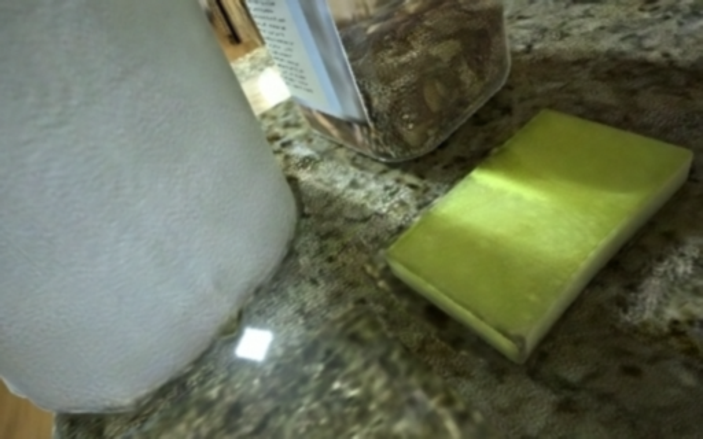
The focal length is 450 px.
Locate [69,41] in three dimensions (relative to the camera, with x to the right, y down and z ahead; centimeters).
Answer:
(-8.8, -5.5, 14.0)

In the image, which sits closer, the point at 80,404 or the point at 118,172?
the point at 118,172

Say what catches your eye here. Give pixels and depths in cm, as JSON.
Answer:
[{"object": "yellow green kitchen sponge", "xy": [489, 224], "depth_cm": 19.5}]

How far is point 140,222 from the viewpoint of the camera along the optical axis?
17.3 centimetres

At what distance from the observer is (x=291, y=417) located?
7.23 inches

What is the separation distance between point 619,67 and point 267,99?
1.419 feet

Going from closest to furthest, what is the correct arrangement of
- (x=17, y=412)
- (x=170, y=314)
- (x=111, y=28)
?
(x=111, y=28), (x=170, y=314), (x=17, y=412)

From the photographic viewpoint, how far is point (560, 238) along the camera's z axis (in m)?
0.179

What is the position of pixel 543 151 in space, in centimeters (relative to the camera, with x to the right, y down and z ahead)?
(9.0, -3.2, 21.3)

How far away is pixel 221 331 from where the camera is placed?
21.7 cm

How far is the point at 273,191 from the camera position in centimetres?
23.7

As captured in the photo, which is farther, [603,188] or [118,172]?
[603,188]

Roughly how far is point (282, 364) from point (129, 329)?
67 millimetres

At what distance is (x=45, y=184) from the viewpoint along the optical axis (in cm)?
15.0

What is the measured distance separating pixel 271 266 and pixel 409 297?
0.251 ft

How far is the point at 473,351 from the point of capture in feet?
0.584

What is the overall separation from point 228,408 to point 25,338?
90mm

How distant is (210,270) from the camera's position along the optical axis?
20.4cm
